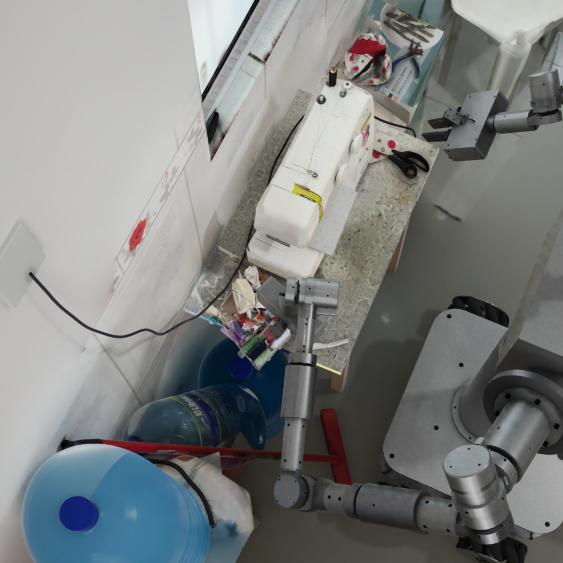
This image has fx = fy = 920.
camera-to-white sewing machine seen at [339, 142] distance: 1.90 m
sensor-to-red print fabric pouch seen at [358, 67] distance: 2.47 m
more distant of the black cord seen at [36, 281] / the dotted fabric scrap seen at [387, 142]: The dotted fabric scrap
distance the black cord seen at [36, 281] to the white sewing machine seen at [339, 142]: 0.89 m
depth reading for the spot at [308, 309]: 1.67 m
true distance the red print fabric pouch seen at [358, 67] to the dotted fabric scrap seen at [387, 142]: 0.36 m
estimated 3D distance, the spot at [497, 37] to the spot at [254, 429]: 1.35 m
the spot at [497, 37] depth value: 2.67 m
